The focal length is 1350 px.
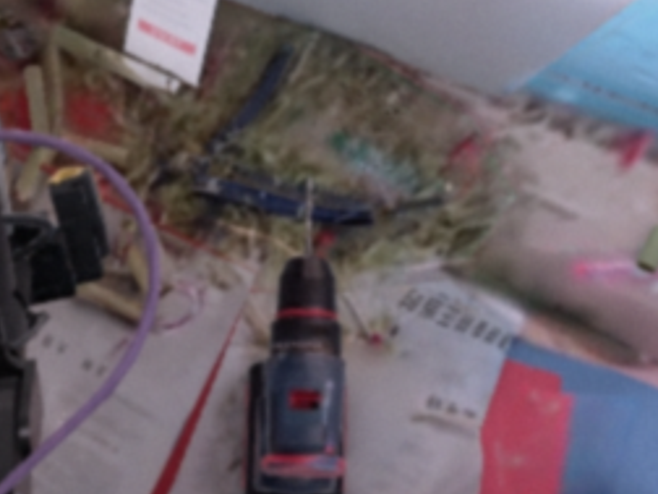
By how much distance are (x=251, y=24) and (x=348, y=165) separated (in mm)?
157

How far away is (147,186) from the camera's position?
114.9cm

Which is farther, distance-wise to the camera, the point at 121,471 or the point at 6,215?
the point at 121,471

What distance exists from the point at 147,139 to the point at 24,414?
1.672ft

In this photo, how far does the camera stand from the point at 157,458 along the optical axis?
3.595 ft

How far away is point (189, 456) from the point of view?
3.605ft

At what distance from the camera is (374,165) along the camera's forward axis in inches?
45.94

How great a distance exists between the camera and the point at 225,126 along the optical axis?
1168 mm

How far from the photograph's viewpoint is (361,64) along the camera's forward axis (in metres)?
1.20

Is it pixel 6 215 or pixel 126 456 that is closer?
pixel 6 215

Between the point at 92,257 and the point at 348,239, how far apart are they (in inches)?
13.50

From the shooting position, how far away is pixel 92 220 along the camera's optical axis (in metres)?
0.85

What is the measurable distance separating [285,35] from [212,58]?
0.07 m

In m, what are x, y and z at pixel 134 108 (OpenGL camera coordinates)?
(-0.170, 0.121, -1.173)

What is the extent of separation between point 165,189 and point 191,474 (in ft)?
0.79

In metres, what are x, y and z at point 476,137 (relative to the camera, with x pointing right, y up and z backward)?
(0.128, 0.096, -1.185)

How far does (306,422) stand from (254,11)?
0.46 meters

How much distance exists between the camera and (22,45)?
1.15 metres

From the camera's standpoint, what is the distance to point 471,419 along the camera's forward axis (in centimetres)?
112.0

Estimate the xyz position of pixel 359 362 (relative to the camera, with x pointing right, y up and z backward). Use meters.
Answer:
(0.024, -0.095, -1.127)

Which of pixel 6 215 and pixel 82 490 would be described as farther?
pixel 82 490
